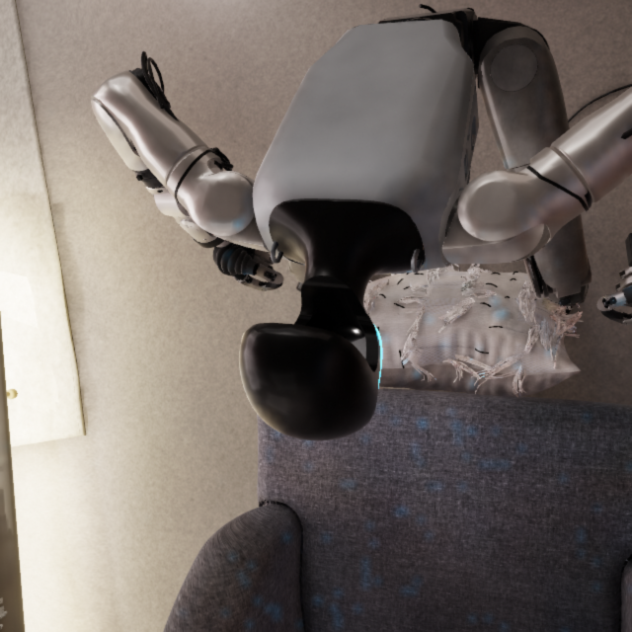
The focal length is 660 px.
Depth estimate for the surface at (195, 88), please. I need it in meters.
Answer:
1.59 metres
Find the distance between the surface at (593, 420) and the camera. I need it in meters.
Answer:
0.95 metres
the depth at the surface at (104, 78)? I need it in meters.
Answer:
1.66 metres
